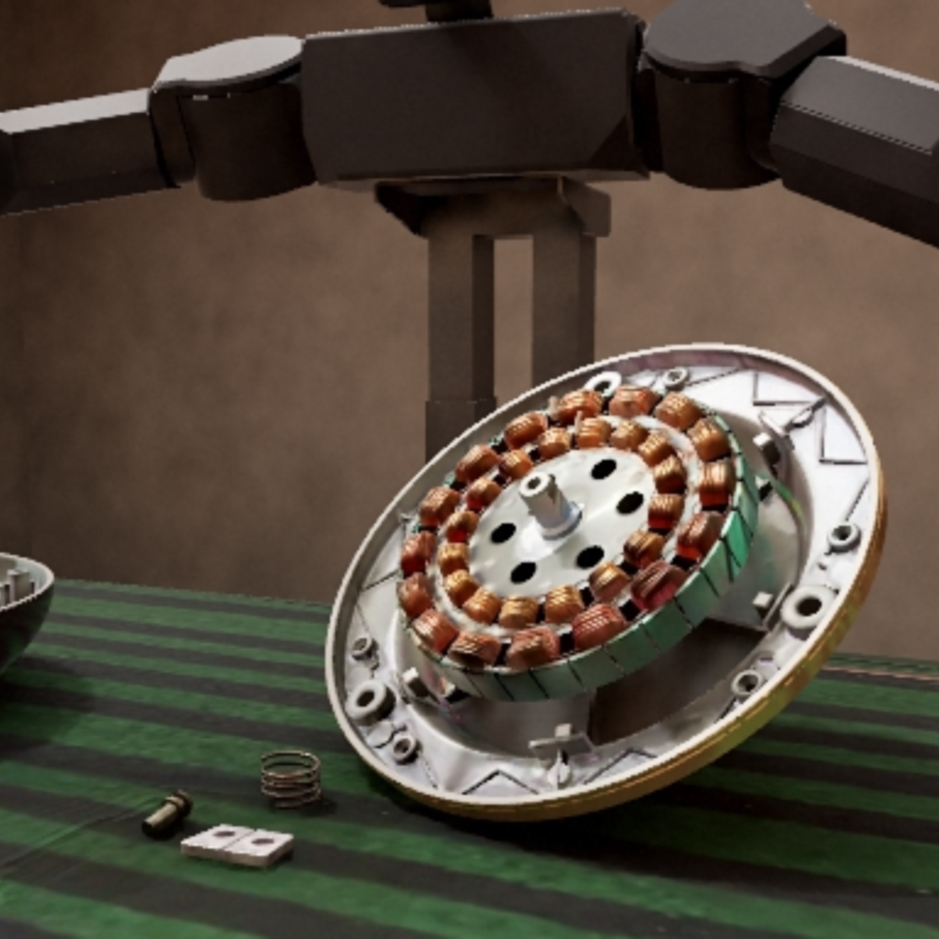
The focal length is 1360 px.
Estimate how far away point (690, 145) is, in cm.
99.9
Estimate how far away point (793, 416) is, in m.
0.451
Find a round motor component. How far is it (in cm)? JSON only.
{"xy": [485, 612], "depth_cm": 43.0}
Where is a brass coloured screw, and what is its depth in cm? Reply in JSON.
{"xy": [182, 805], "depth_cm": 40.6}
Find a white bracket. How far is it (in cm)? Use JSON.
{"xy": [240, 842], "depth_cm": 38.4}
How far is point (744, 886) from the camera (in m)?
0.362
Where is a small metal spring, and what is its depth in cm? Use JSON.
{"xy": [282, 778], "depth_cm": 41.7}
